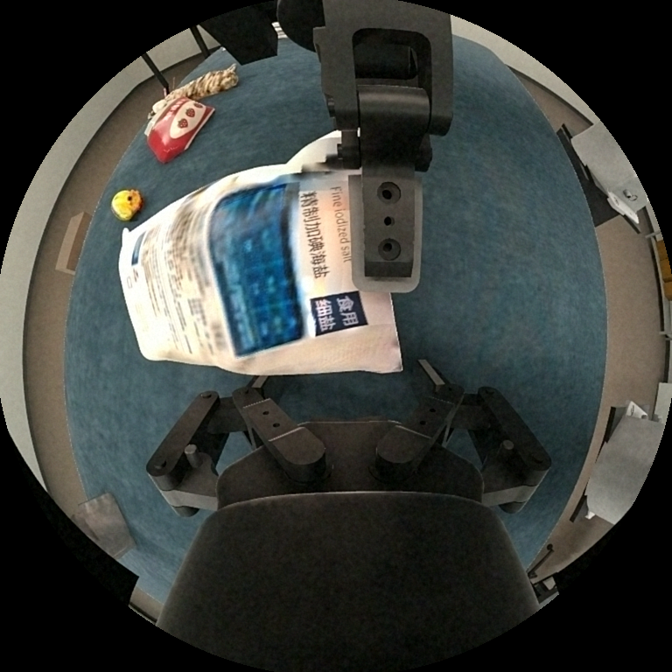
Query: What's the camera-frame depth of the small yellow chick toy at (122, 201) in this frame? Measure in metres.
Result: That's 0.147 m.
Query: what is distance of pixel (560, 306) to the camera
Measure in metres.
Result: 0.150 m from the camera.
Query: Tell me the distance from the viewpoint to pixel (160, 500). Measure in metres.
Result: The depth is 0.160 m.
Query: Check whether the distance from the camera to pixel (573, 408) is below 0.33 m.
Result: Yes
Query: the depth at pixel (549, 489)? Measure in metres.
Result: Maybe 0.140 m.
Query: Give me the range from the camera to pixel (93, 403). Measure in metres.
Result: Its depth is about 0.170 m.
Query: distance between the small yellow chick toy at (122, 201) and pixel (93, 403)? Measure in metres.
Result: I'd say 0.239 m.
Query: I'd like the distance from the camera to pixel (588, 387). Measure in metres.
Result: Roughly 0.143 m from the viewpoint.
